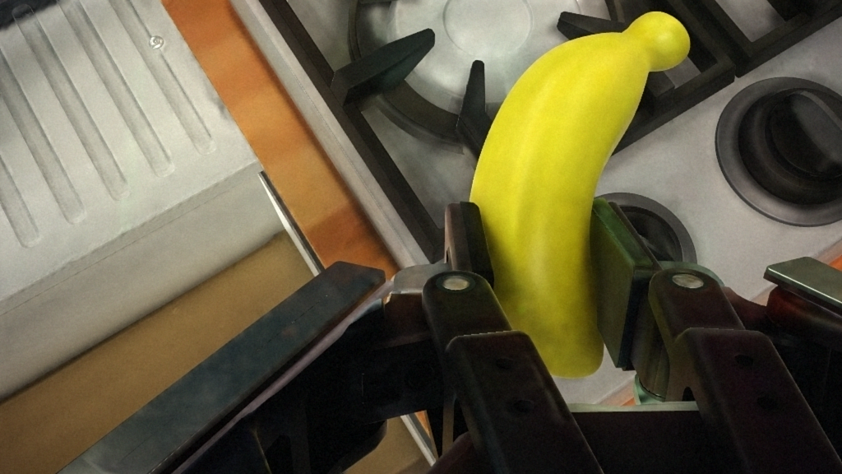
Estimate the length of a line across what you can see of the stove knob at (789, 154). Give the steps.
Actual size ≈ 4.3 cm
Edges: (789, 89), (789, 202)
Apparent size = 202 - 89 = 113 px
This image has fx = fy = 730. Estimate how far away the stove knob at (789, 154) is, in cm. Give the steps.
Depth = focal length × actual size / apparent size = 730 × 4.3 / 113 = 27.8 cm
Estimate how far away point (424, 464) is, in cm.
32.5
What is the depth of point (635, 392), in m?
0.135
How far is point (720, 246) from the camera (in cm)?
26.4
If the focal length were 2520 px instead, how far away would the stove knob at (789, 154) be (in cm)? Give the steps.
Depth = focal length × actual size / apparent size = 2520 × 4.3 / 113 = 95.9 cm
